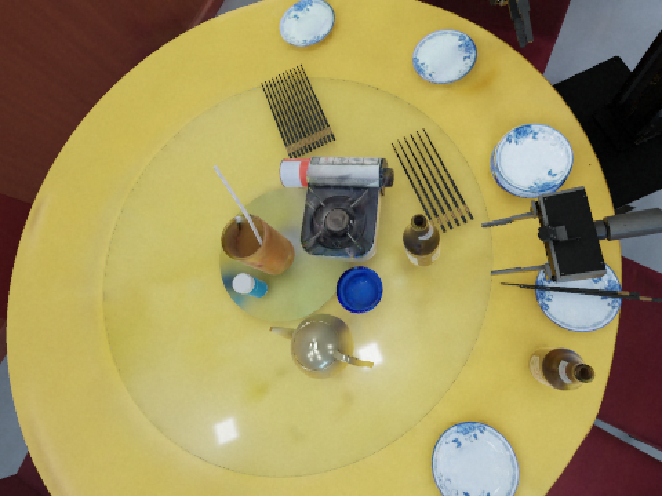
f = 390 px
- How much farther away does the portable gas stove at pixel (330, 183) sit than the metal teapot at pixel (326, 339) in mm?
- 121 mm
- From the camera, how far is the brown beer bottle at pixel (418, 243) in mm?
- 709 mm
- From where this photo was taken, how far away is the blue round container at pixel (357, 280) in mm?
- 875 mm
